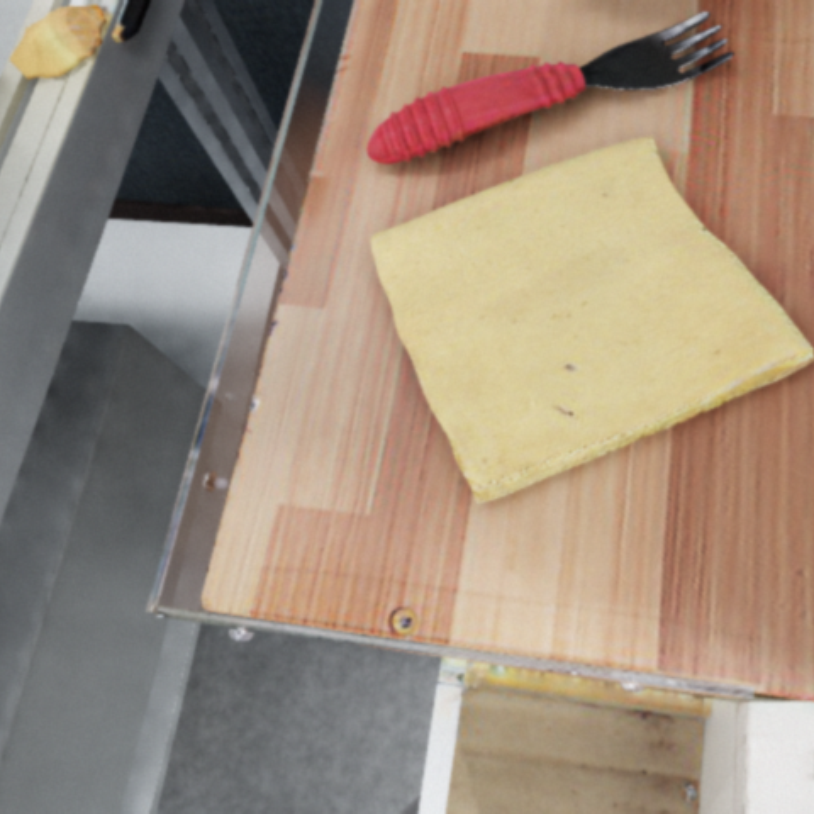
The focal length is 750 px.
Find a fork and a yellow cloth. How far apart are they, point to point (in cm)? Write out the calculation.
Fork: pixel (485, 104), depth ≈ 27.1 cm
Yellow cloth: pixel (633, 333), depth ≈ 24.4 cm
Gap in the image plane ≈ 9.8 cm
Depth gap = 27.1 - 24.4 = 2.7 cm
Total distance = sqrt(gap in the image plane^2 + depth gap^2) = sqrt(9.8^2 + 2.7^2) = 10.2 cm
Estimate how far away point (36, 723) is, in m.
0.450
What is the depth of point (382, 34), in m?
0.305
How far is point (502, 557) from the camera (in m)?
0.230
